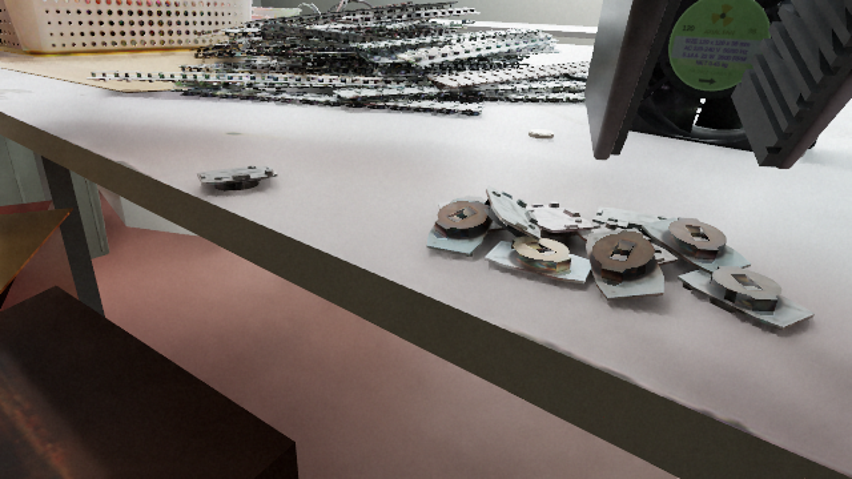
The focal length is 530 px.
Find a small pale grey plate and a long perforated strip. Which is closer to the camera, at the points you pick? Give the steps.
Small pale grey plate: at (232, 174), depth ≈ 22.5 cm
Long perforated strip: at (318, 99), depth ≈ 41.3 cm
Comparison: 22.5 < 41.3
Answer: small pale grey plate
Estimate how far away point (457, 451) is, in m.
1.08
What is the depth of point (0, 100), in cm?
39.4
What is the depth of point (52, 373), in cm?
40.3
